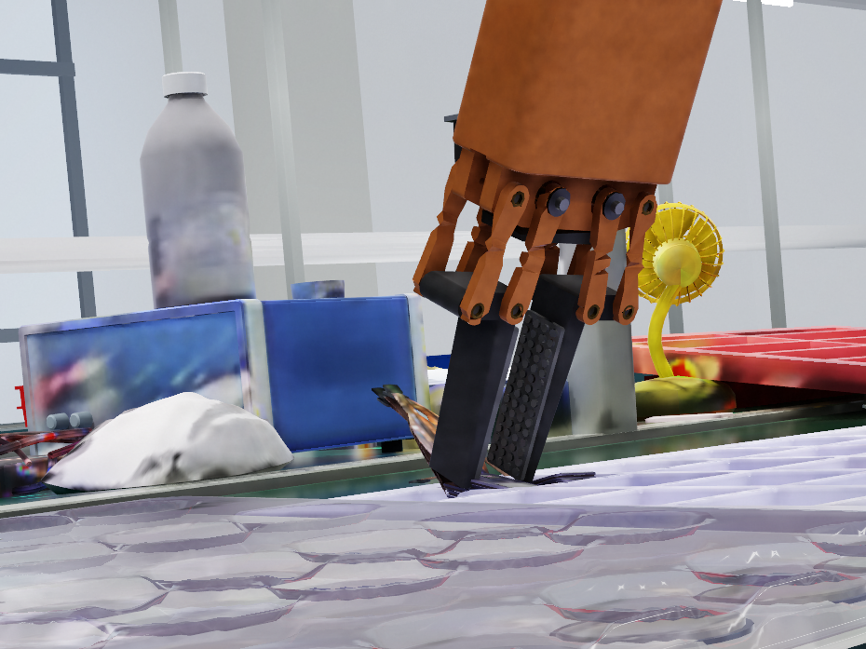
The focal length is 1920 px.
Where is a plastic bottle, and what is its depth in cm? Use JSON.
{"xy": [204, 201], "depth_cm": 138.4}
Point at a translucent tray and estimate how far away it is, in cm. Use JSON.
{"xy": [362, 609], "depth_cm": 36.5}
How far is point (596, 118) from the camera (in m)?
0.666
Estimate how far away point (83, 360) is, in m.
1.348
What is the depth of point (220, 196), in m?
1.390
